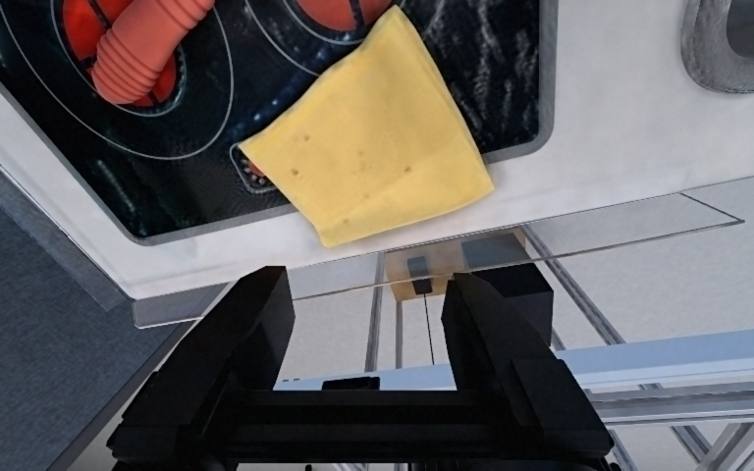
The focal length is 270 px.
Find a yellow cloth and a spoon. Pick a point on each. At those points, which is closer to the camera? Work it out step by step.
Yellow cloth: pixel (405, 119), depth ≈ 13.3 cm
Spoon: pixel (152, 24), depth ≈ 11.2 cm
Comparison: 11.2 < 13.3
Answer: spoon
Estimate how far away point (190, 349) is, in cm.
6.0
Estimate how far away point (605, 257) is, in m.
0.966
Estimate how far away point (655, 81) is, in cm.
12.8
